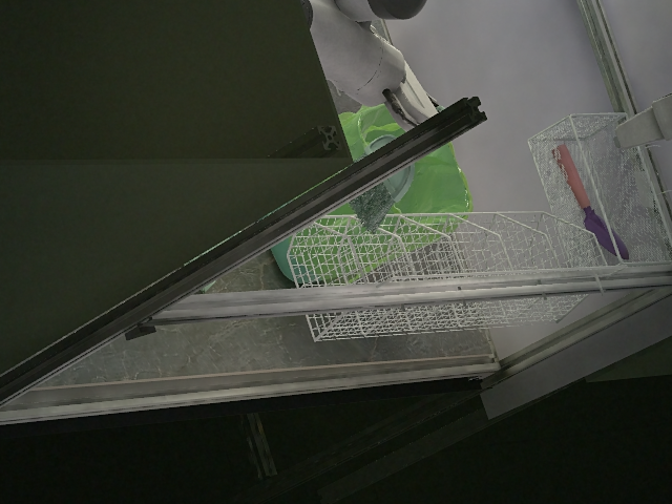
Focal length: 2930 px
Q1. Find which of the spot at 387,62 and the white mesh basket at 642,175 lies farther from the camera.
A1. the white mesh basket at 642,175

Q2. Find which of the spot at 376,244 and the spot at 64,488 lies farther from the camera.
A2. the spot at 64,488

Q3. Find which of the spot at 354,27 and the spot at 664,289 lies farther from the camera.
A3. the spot at 664,289

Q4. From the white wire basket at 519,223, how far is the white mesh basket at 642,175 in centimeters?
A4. 31 centimetres

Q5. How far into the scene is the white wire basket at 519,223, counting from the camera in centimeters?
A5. 443 centimetres

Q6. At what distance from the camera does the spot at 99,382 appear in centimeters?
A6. 418 centimetres

